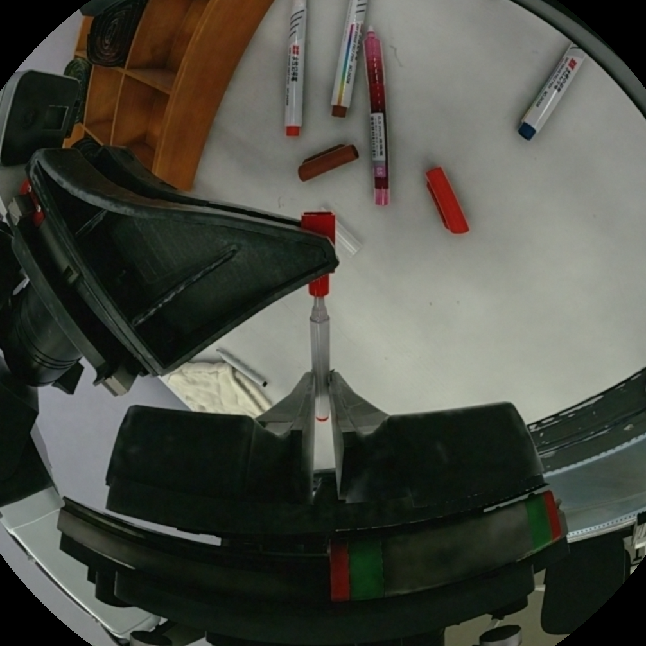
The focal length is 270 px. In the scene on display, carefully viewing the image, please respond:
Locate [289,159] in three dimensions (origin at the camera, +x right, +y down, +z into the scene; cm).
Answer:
(-2.4, -11.7, 17.2)

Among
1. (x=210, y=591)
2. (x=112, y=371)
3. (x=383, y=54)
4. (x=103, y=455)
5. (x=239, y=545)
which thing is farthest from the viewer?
(x=103, y=455)

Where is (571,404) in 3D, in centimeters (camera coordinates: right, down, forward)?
(23.3, 7.7, 17.4)

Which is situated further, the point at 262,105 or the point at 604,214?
the point at 262,105

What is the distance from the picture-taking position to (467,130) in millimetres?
115

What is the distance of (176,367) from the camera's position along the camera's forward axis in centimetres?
9.0

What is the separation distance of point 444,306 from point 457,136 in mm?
118

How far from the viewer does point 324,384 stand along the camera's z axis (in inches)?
5.47

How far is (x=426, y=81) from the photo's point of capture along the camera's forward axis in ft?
0.348

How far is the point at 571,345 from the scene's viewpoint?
0.151 metres

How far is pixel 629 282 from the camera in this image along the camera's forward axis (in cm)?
10.3

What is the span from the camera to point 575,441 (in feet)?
0.614

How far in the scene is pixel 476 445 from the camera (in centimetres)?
2.7

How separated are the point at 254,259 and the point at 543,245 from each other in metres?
0.170

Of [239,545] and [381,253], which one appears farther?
[381,253]

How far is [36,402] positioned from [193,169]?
0.724ft

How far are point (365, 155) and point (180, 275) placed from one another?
133mm
